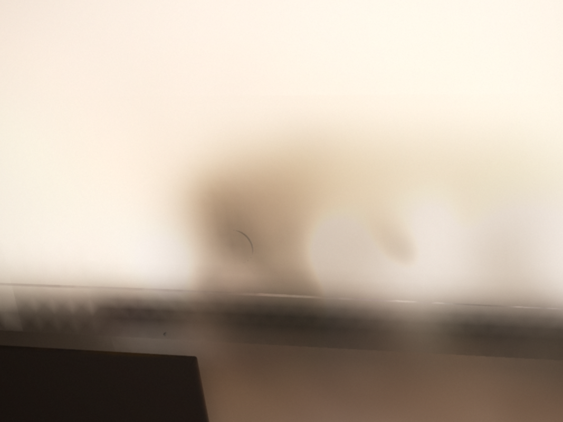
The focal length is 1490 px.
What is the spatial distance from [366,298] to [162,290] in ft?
1.172

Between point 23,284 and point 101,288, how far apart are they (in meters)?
0.152

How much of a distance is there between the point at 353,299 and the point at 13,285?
0.618m

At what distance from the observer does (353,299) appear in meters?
2.394

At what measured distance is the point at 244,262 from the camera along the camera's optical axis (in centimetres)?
243.4

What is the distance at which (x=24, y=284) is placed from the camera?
2.605m

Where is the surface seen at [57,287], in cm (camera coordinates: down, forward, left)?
(13.1, 257.6, 38.7)

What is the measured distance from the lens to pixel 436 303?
2352 mm

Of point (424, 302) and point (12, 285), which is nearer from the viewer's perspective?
point (424, 302)

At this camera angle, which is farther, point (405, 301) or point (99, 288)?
point (99, 288)

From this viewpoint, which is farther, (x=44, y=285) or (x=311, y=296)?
(x=44, y=285)

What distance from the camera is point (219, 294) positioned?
2.471 metres

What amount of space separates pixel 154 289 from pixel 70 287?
0.509 ft

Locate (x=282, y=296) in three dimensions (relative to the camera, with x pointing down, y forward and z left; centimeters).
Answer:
(13.9, 243.6, -0.2)

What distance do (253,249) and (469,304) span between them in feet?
1.183

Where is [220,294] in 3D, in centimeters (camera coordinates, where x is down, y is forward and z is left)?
(13.8, 247.0, 10.1)

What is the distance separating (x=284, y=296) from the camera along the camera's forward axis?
7.988 ft

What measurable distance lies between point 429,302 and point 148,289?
487 mm

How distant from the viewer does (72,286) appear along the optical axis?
257.1cm

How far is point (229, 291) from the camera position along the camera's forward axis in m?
2.473

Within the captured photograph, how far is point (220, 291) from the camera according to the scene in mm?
2477
